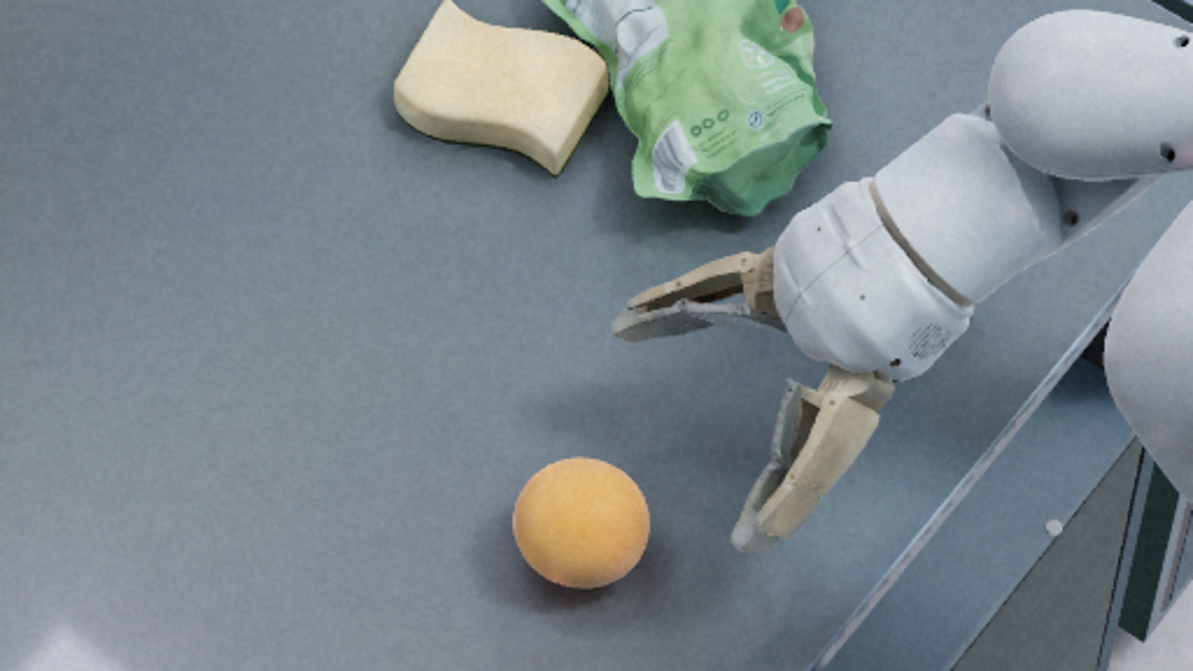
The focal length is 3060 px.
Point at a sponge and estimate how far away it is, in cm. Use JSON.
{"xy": [502, 87], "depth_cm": 172.0}
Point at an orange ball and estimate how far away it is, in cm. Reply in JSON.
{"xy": [574, 513], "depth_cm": 154.1}
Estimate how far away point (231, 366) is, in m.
1.669
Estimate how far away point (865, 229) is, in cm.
147.3
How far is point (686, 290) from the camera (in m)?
1.558
